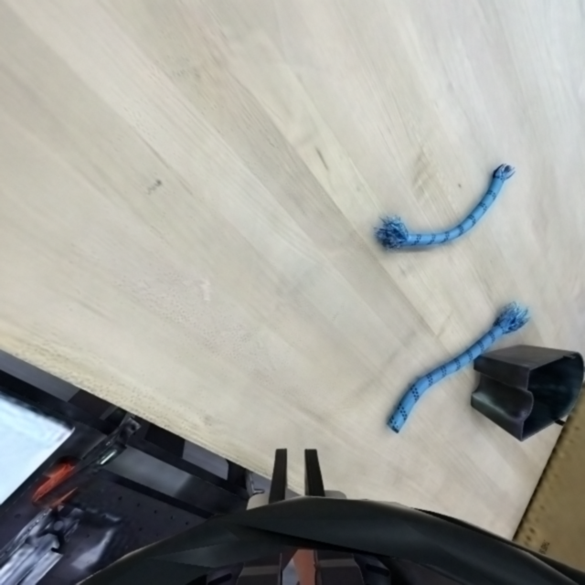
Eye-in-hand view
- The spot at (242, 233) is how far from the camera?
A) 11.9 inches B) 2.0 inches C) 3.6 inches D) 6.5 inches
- D) 6.5 inches
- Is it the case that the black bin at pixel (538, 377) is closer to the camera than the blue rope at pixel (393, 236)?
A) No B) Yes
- A) No
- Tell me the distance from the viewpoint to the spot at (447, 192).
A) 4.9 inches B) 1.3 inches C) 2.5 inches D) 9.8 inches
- D) 9.8 inches
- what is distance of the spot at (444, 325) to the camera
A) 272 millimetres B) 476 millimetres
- A) 272 millimetres
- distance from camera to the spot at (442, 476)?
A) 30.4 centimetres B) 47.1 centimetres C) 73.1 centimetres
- A) 30.4 centimetres
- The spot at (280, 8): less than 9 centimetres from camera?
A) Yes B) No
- B) No
